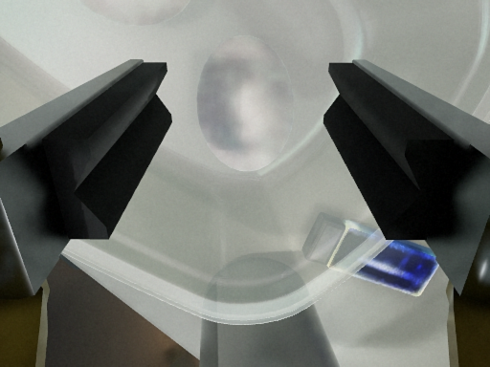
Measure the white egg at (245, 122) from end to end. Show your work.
Real size ~ 5.4 cm
Edges: (245, 35), (245, 171)
Apparent size = 171 - 35 = 136 px
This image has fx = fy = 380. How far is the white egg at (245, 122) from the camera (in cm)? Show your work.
Distance = focal length * real size / apparent size = 380 * 5.4 / 136 = 15.1 cm
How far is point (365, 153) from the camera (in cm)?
9.0
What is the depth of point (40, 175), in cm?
6.1
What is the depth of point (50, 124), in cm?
6.5
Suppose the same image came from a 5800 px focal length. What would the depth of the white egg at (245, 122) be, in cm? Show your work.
Distance = focal length * real size / apparent size = 5800 * 5.4 / 136 = 230.3 cm
